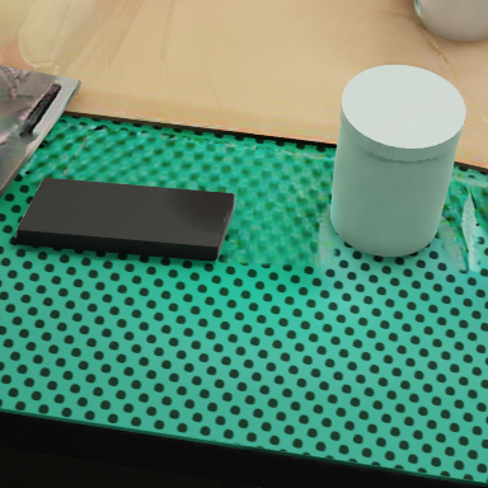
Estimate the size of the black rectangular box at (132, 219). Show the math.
Actual size ≈ 16.8 cm
Edge pixels: (26, 210), (227, 227)
Apparent size = √((227 − 26)² + (227 − 210)²) = 202 px
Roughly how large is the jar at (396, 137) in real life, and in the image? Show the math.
Actual size ≈ 16.3 cm
Edge pixels: (374, 255), (411, 66)
Apparent size = √((411 − 374)² + (255 − 66)²) = 193 px
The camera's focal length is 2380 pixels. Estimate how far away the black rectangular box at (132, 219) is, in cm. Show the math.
Distance from the camera = focal length × actual size ÷ apparent size = 2380 × 16.8 ÷ 202 = 197.9 cm
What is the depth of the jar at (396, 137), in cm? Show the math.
Distance from the camera = focal length × actual size ÷ apparent size = 2380 × 16.3 ÷ 193 = 201.0 cm
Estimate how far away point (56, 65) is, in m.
2.141
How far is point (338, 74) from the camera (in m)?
2.174
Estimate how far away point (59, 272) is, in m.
1.966
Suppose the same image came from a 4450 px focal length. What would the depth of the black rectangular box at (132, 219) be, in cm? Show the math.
Distance from the camera = focal length × actual size ÷ apparent size = 4450 × 16.8 ÷ 202 = 370.1 cm
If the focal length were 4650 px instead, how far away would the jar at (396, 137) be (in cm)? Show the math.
Distance from the camera = focal length × actual size ÷ apparent size = 4650 × 16.3 ÷ 193 = 392.7 cm
